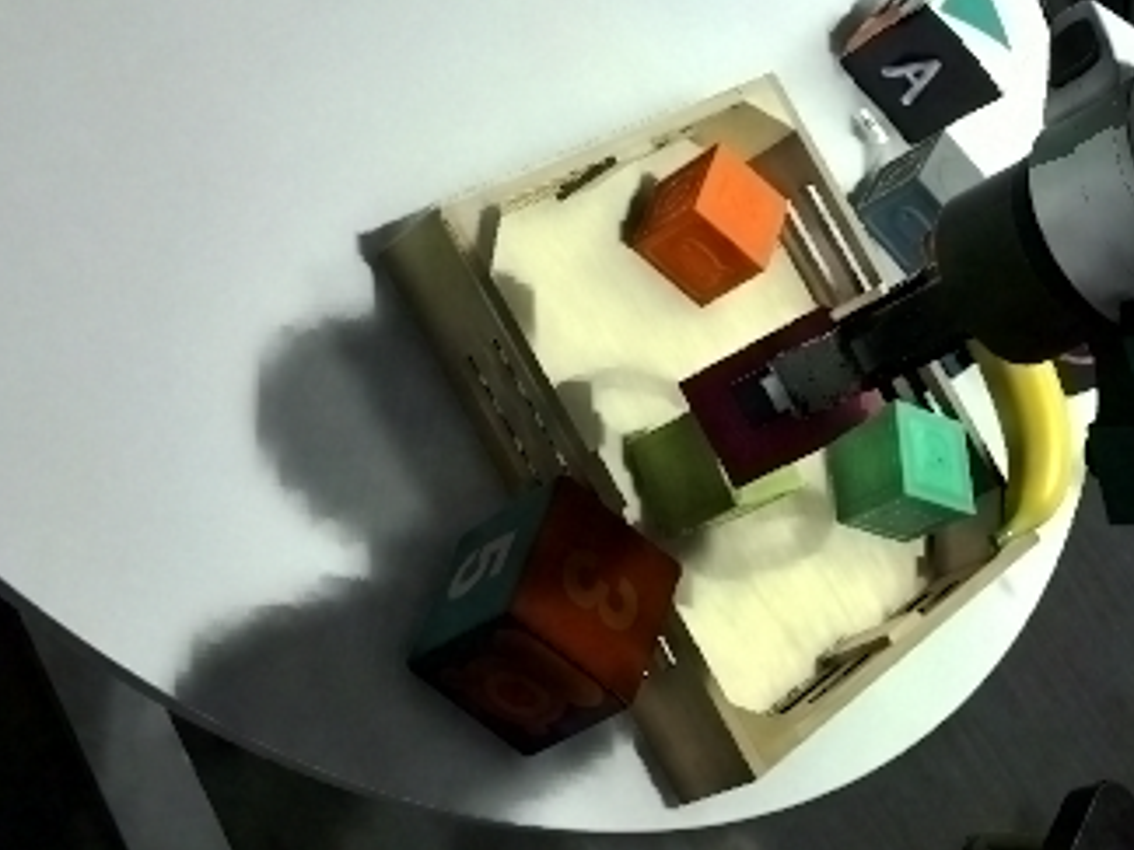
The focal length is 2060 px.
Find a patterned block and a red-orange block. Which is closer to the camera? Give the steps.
Patterned block: at (537, 662), depth ≈ 85.5 cm
Red-orange block: at (677, 236), depth ≈ 107.1 cm
Compare the depths: 85.5 < 107.1
Closer to the camera: patterned block
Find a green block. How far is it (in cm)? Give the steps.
Location: (904, 452)
Edges: (833, 479), (969, 462)
Size in the image = √((969 − 833)² + (479 − 462)²) = 137 px
Actual size ≈ 7.3 cm
Distance = focal length × actual size / size in the image = 2060 × 7.3 / 137 = 109.8 cm
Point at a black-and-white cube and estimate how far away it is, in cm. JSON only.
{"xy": [939, 71], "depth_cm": 125.2}
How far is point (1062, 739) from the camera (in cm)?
231.5
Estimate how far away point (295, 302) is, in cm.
93.7
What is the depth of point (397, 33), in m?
1.05
